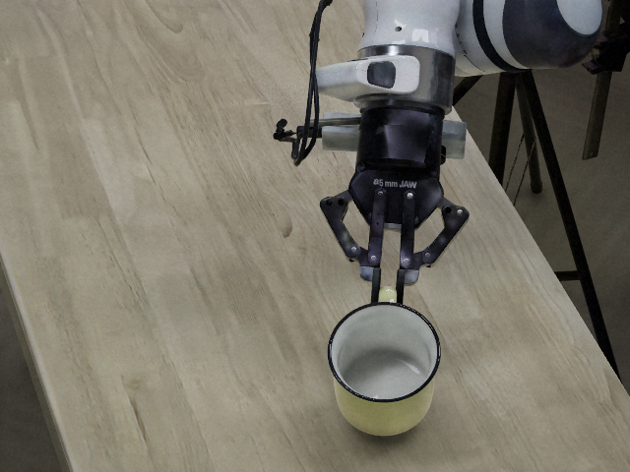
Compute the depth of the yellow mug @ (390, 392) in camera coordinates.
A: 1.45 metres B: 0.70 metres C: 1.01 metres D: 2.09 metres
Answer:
D
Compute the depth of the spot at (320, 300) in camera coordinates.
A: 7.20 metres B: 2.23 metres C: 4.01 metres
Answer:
B
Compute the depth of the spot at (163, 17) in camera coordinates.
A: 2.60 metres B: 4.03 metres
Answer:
A
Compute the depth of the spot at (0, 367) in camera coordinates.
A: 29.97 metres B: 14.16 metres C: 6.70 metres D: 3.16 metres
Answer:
D
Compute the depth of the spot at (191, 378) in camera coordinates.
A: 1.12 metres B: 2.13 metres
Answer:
B
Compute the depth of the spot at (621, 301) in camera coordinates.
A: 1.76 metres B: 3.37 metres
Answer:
B
